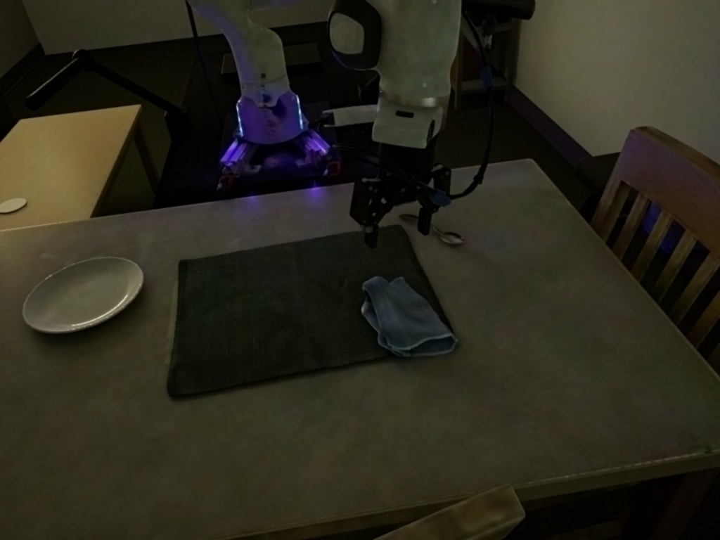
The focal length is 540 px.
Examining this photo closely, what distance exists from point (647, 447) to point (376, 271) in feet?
1.592

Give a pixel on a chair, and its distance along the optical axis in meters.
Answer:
[680,164], 0.926 meters

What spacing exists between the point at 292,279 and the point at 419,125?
1.385 ft

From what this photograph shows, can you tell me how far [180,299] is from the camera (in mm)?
932

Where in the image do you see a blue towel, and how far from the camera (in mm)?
(421, 333), 776 mm

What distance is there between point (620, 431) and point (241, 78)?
1.029 metres

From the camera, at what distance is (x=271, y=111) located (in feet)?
4.123

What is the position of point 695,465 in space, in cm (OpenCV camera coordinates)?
(40.2, 23.4, 65.1)

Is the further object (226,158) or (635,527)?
(226,158)

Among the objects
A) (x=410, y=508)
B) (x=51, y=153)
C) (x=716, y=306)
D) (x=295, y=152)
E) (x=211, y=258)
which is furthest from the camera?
(x=51, y=153)

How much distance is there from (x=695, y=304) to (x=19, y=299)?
6.571 feet

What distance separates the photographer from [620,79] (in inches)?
88.50

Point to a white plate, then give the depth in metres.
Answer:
(98, 286), 0.964 metres

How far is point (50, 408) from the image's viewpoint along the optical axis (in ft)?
2.527

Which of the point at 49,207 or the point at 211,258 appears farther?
the point at 49,207

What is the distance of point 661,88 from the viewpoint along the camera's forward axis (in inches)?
79.07

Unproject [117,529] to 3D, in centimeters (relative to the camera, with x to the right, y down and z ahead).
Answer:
(-27.8, 29.8, 62.4)

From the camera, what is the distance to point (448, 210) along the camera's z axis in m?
1.095

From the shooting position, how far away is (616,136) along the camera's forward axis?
2334 mm

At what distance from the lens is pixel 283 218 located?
1.118 m
